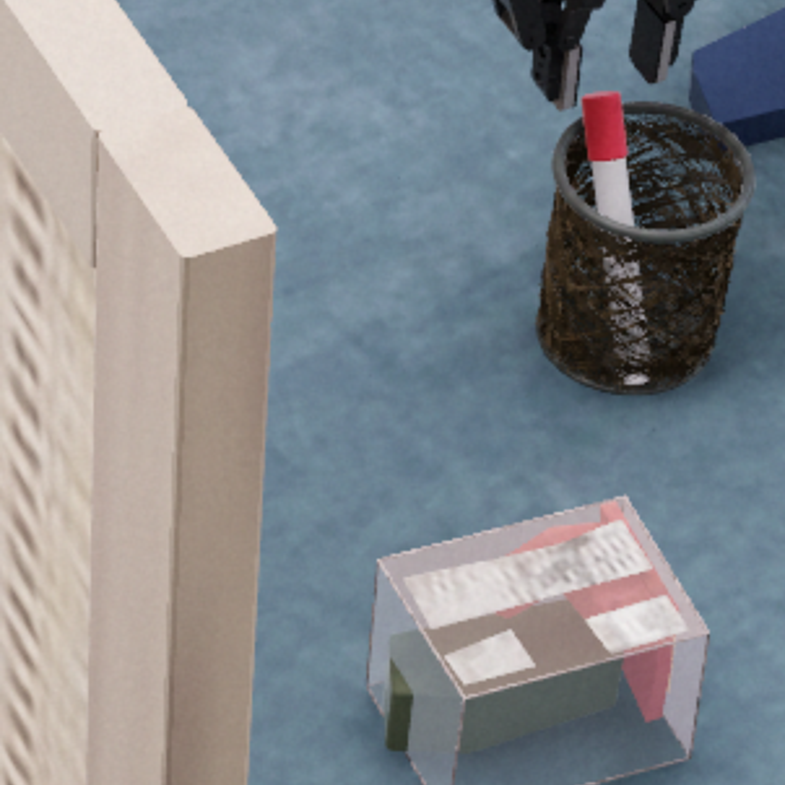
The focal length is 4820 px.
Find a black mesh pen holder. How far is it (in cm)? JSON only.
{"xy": [679, 354], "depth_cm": 214.5}
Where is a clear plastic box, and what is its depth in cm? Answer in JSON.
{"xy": [469, 643], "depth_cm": 192.6}
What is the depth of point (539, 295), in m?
2.167
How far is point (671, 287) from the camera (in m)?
2.204
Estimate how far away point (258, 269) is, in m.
0.773
